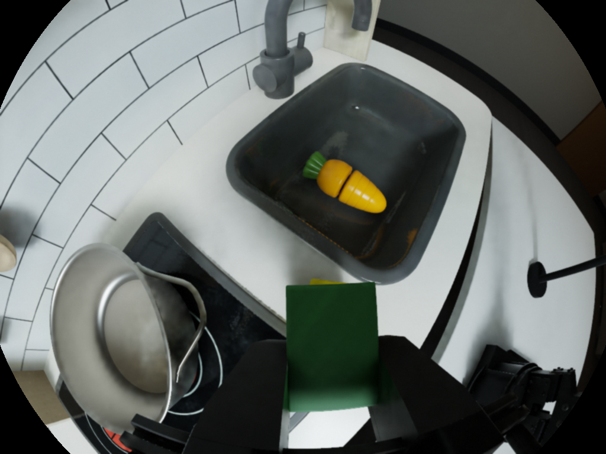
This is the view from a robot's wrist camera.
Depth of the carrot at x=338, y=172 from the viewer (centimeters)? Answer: Approximately 21 cm
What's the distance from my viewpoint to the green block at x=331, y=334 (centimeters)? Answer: Approximately 6 cm
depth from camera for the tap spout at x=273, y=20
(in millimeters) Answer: Approximately 130 mm
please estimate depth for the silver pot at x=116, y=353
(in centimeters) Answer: Approximately 12 cm
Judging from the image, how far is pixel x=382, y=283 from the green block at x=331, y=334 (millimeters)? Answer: Approximately 101 mm
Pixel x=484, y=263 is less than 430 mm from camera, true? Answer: Yes
